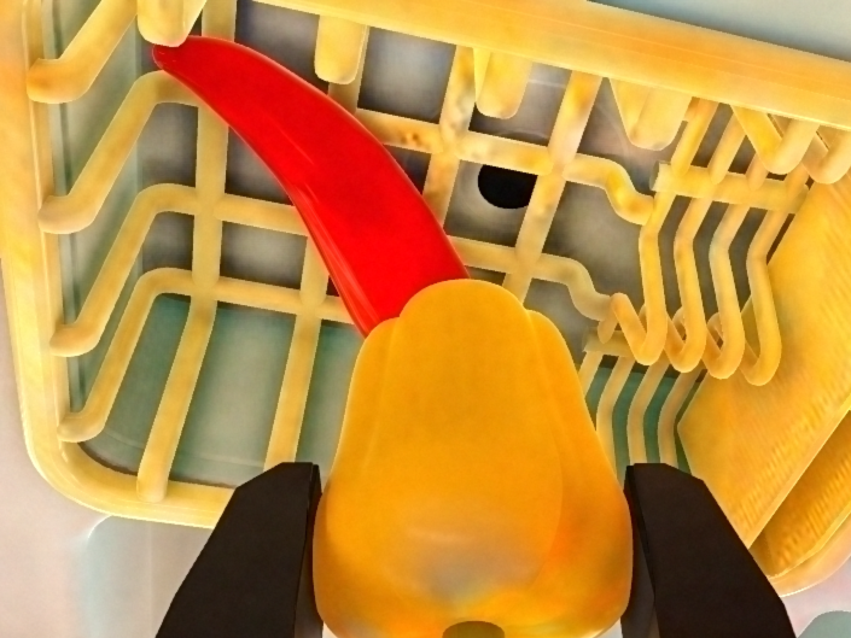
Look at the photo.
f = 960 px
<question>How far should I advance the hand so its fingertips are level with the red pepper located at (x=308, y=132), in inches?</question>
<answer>Approx. 2.6 in.</answer>
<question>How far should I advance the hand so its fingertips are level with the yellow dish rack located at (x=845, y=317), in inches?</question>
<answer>Approx. 1.9 in.</answer>
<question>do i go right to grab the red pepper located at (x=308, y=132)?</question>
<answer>no</answer>
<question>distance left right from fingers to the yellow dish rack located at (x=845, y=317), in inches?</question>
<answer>Roughly 2.9 in to the right for the yellow dish rack located at (x=845, y=317).</answer>
